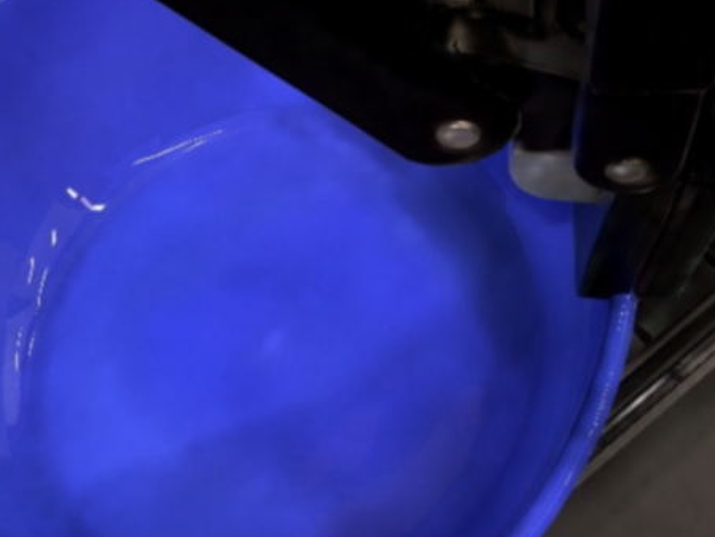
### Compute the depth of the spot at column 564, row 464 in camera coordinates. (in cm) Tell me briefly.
The spot at column 564, row 464 lies at roughly 15.2 cm from the camera.

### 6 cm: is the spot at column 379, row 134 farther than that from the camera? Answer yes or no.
yes

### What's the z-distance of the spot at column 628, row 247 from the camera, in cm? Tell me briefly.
From the viewpoint of this photo, the spot at column 628, row 247 is 14.7 cm away.

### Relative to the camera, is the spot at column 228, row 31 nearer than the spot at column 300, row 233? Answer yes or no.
yes

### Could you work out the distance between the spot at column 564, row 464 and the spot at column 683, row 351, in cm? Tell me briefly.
Straight-line distance, the spot at column 564, row 464 to the spot at column 683, row 351: 11.8 cm.

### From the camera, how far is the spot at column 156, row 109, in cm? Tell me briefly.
In camera coordinates, the spot at column 156, row 109 has a depth of 23.8 cm.

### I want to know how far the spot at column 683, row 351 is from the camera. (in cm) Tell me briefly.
The distance from the camera to the spot at column 683, row 351 is 26.1 cm.

